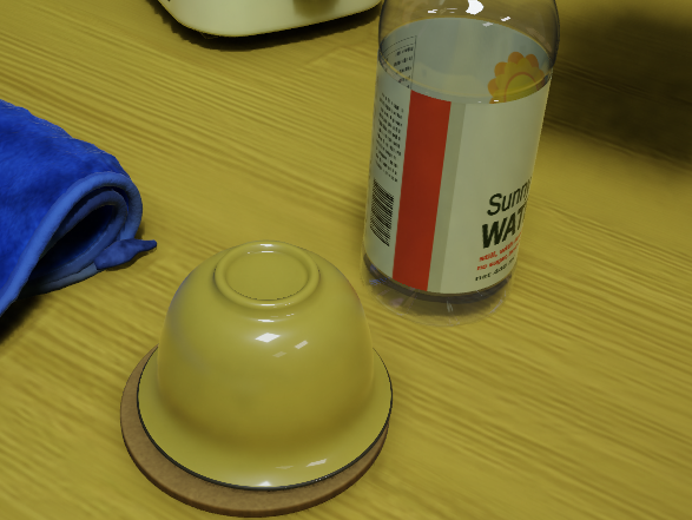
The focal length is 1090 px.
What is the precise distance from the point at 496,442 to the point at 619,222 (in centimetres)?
14.9

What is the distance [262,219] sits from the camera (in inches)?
18.80

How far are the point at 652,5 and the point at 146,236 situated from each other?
1.197 feet

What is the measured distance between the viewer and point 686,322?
1.441 feet

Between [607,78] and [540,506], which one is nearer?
[540,506]

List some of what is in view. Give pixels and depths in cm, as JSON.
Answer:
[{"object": "round coaster", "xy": [178, 482], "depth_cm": 35.9}, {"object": "clear water bottle", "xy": [424, 209], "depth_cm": 39.3}, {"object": "yellow teacup bowl", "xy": [225, 405], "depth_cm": 34.8}]

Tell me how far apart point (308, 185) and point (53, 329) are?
138mm

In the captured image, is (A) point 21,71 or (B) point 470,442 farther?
(A) point 21,71

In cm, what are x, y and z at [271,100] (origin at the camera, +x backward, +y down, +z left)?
(-55.5, -8.1, 3.8)

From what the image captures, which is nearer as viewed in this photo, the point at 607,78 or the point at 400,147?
the point at 400,147

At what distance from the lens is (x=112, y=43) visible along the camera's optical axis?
1.943 feet

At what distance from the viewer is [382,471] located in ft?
1.222

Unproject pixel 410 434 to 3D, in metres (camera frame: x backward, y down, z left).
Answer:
(-0.386, 0.061, -0.023)

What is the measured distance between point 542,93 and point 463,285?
8.0cm

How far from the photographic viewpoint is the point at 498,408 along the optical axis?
398 millimetres

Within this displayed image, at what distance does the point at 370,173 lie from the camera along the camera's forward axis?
0.412m

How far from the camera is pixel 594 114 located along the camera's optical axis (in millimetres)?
560

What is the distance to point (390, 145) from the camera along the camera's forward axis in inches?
15.29
